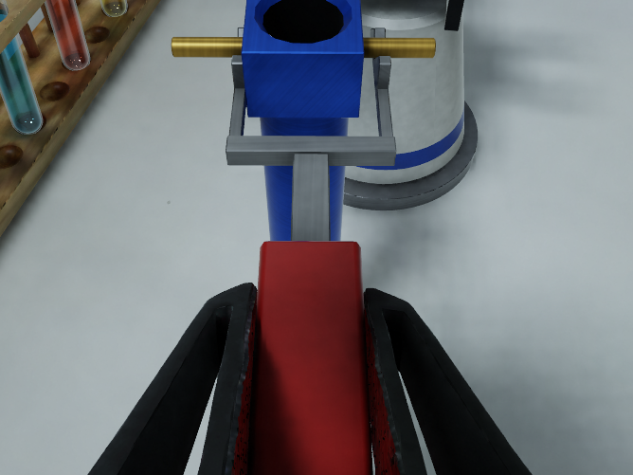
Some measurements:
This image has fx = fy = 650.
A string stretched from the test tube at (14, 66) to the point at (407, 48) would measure 27 cm.
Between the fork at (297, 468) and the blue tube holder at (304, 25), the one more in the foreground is the fork.
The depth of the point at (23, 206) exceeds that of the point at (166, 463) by 28 cm.
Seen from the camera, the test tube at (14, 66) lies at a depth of 35 cm.
